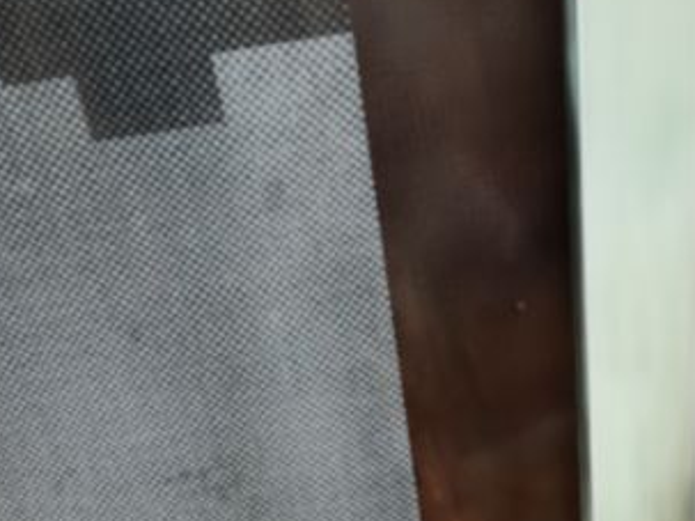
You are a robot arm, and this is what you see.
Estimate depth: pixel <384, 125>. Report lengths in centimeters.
about 32.4cm
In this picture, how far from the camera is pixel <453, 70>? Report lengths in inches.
about 12.5in
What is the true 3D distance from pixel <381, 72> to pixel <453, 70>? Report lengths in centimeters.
about 2.2cm
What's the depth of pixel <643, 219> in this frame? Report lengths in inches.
about 12.5in
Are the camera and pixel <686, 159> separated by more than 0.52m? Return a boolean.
false
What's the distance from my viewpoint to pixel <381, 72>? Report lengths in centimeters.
about 31.7cm
